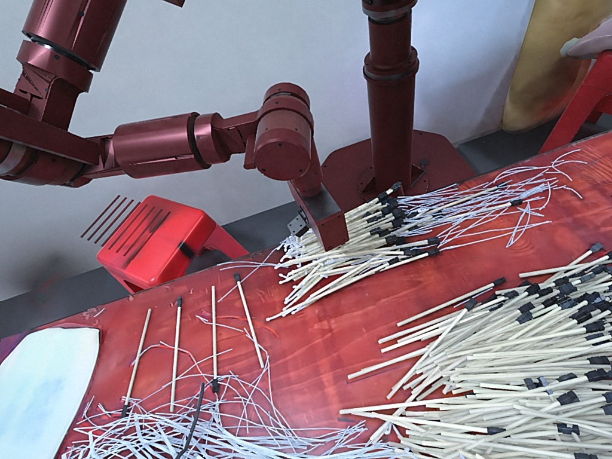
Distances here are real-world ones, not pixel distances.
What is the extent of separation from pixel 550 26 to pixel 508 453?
140.7cm

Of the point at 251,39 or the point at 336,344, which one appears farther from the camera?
the point at 251,39

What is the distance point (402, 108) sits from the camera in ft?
3.060

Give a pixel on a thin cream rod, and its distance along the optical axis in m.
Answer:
(390, 262), 0.619 m

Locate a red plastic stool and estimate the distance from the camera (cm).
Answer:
(159, 252), 103.0 cm

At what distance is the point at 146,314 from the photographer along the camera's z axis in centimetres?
69.0

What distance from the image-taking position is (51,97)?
1.176 ft

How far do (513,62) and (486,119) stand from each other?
261 mm

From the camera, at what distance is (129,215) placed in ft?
3.797

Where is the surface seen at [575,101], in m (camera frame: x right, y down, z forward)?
(0.954, -0.454, 1.202)

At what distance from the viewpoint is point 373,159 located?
1.142 m

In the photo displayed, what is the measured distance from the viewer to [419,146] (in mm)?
1350

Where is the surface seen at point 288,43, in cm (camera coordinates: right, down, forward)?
(-5.6, -59.3, 108.3)

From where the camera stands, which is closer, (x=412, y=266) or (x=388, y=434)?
(x=388, y=434)

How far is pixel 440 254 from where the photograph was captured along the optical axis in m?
0.626

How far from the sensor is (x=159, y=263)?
3.297ft

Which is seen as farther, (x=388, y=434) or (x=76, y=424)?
(x=76, y=424)

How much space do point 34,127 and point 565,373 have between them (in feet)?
2.186

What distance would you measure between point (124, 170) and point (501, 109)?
1.641m
